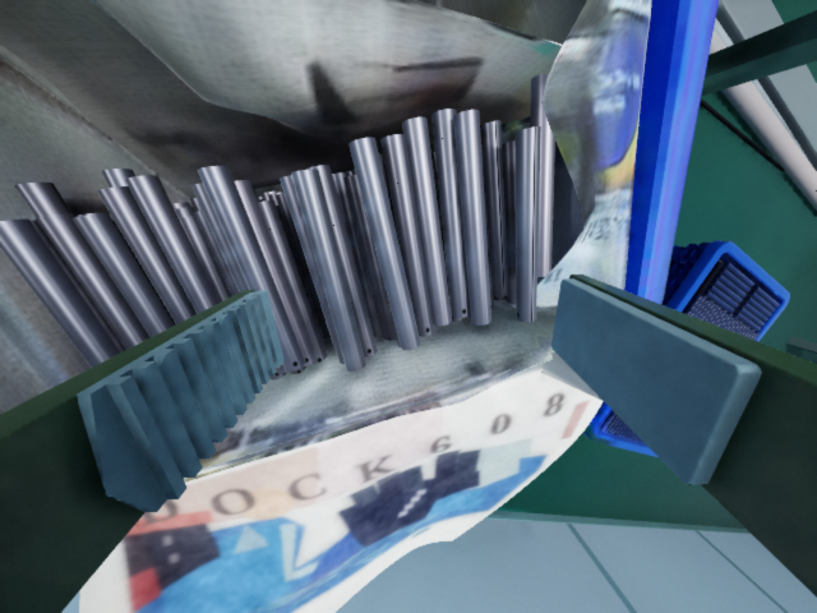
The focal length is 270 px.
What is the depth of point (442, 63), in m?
0.17
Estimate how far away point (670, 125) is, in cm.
15.9
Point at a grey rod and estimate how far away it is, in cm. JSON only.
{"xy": [464, 132], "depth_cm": 16.4}
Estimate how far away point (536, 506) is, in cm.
134.3
